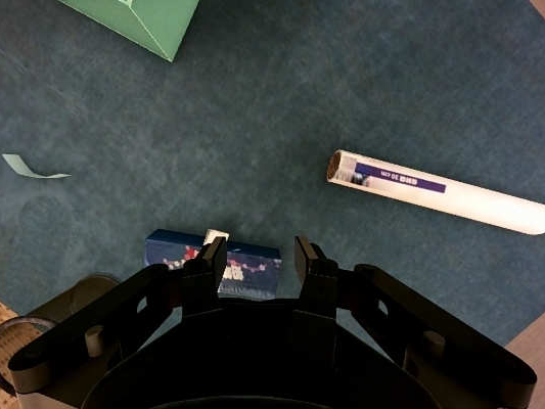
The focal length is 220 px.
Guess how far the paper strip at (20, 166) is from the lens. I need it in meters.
0.238 m.
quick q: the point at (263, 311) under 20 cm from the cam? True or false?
True.
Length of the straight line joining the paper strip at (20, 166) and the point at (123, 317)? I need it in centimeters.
30.9 cm.
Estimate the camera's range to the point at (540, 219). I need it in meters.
0.275 m.
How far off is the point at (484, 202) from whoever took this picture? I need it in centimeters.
26.6 cm.
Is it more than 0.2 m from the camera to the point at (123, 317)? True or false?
False.
